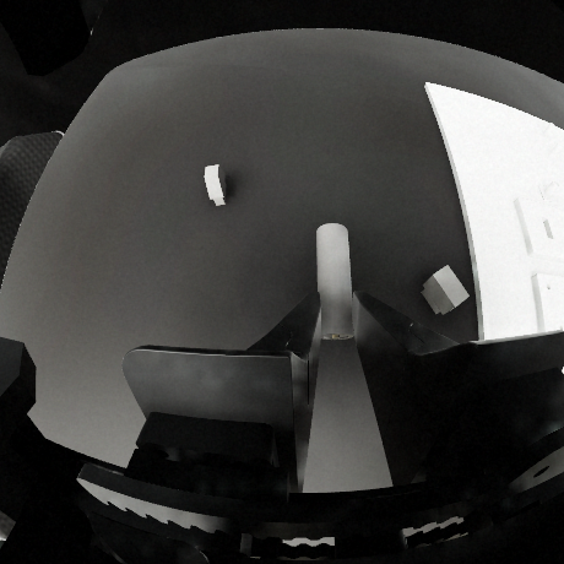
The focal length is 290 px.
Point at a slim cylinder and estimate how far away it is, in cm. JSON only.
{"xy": [331, 248], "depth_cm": 12.1}
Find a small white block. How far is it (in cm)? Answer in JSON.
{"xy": [218, 184], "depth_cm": 17.2}
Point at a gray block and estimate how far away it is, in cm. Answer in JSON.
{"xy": [454, 293], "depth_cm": 13.7}
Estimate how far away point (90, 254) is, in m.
0.179
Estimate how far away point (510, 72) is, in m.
0.293
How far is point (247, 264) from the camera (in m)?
0.173
